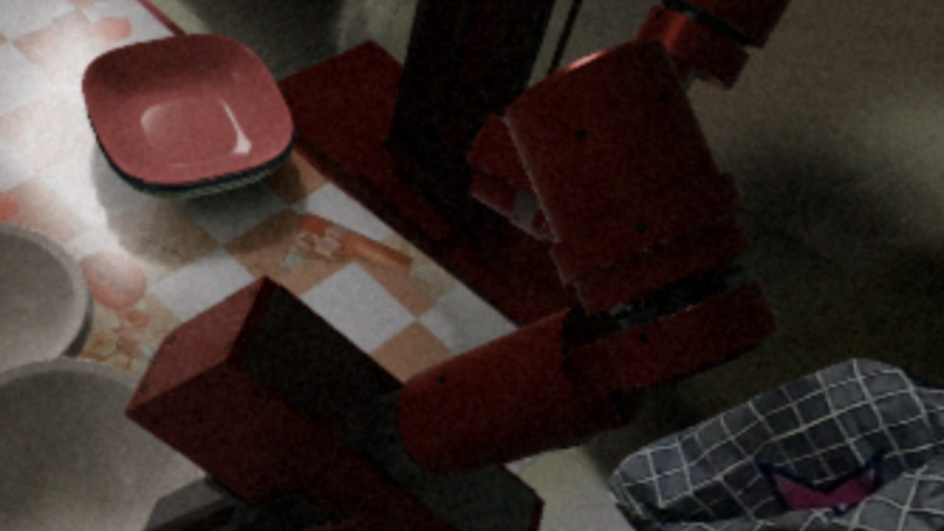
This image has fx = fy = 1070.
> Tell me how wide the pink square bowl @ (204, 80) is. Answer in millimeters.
Around 145 mm
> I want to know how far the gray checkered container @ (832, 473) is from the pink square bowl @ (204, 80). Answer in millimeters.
Around 796 mm
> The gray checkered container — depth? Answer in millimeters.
Around 1186 mm
